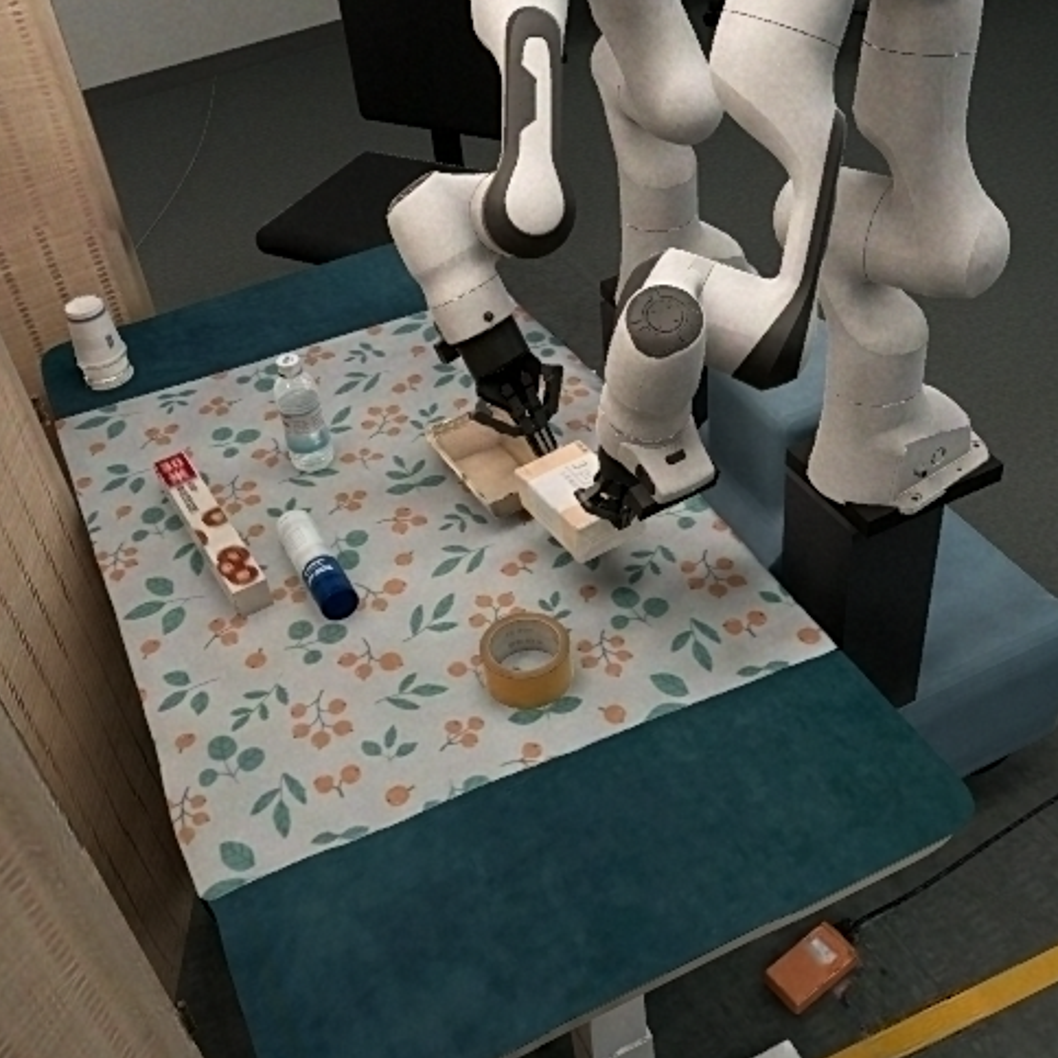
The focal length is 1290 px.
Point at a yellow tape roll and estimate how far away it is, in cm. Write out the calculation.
Location: (511, 629)
Opposite edges: (518, 613), (534, 706)
Apparent size = sqrt((534 - 518)^2 + (706 - 613)^2) = 94 px
Real size: about 10.7 cm
Depth = focal length * real size / apparent size = 1290 * 10.7 / 94 = 146.8 cm
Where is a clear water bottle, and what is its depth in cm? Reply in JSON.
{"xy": [301, 397], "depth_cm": 165.2}
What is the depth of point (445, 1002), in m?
1.14
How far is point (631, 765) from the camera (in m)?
1.31
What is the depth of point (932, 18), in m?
1.22
